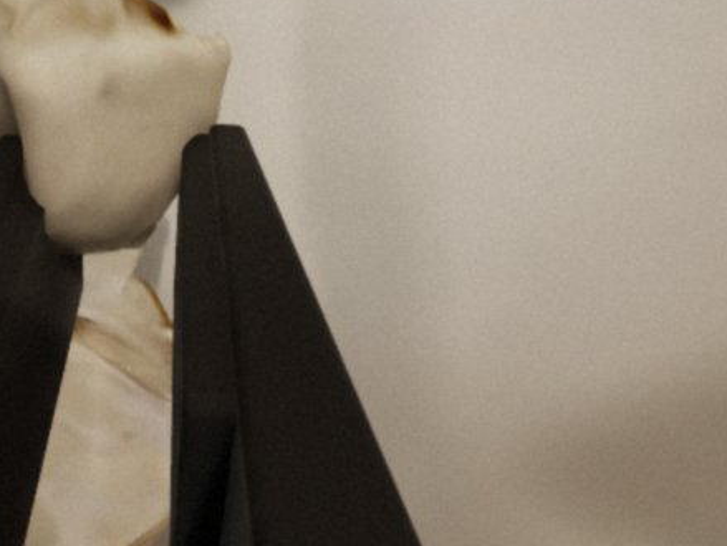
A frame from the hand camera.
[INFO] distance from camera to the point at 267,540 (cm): 3
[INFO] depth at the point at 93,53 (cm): 5
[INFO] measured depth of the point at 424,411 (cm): 17
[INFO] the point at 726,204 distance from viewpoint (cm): 15
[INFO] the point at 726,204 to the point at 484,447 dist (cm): 7
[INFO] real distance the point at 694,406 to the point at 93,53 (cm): 15
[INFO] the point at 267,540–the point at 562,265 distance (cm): 15
